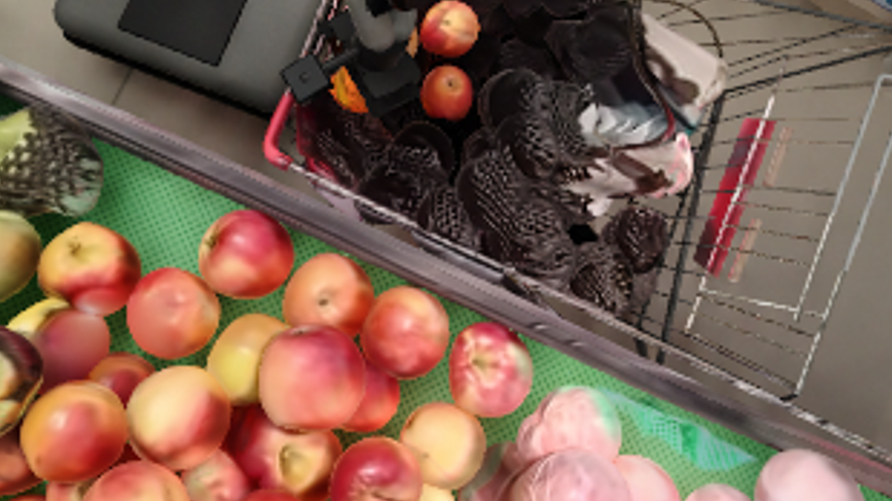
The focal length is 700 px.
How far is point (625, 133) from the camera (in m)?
0.861
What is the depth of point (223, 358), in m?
0.553
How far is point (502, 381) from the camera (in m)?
0.571
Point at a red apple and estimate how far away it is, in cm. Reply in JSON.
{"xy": [415, 341], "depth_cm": 57.5}
